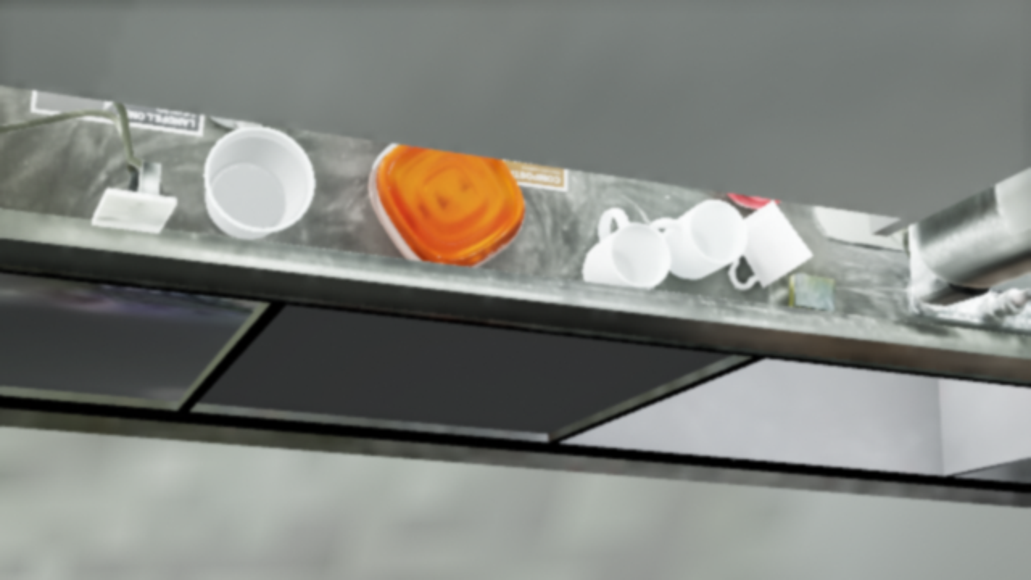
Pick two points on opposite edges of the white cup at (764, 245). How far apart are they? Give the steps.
Actual span ≈ 9.1 cm
Edges: (729, 269), (792, 228)
Span in pixels = sqrt((792 - 729)^2 + (269 - 228)^2) = 75 px
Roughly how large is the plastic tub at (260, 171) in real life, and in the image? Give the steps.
Actual span ≈ 11.9 cm
Edges: (259, 127), (259, 238)
Span in pixels = 238 - 127 = 111 px
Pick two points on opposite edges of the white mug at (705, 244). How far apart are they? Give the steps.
Actual span ≈ 7.9 cm
Edges: (691, 210), (717, 270)
Span in pixels = sqrt((717 - 691)^2 + (270 - 210)^2) = 65 px
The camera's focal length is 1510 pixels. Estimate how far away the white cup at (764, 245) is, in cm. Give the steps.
Distance = focal length * actual span / span in pixels = 1510 * 9.1 / 75 = 183.2 cm
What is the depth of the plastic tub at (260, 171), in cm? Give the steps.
Distance = focal length * actual span / span in pixels = 1510 * 11.9 / 111 = 161.9 cm
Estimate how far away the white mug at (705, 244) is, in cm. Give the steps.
Distance = focal length * actual span / span in pixels = 1510 * 7.9 / 65 = 183.5 cm
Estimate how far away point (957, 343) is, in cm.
184.5
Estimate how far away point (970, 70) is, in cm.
103.4
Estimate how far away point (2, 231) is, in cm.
147.1
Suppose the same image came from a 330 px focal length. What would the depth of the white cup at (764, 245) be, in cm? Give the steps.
Distance = focal length * actual span / span in pixels = 330 * 9.1 / 75 = 40.0 cm
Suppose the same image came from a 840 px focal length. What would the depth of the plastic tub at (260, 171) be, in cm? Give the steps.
Distance = focal length * actual span / span in pixels = 840 * 11.9 / 111 = 90.1 cm
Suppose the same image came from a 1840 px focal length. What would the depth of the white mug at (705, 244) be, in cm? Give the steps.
Distance = focal length * actual span / span in pixels = 1840 * 7.9 / 65 = 223.6 cm
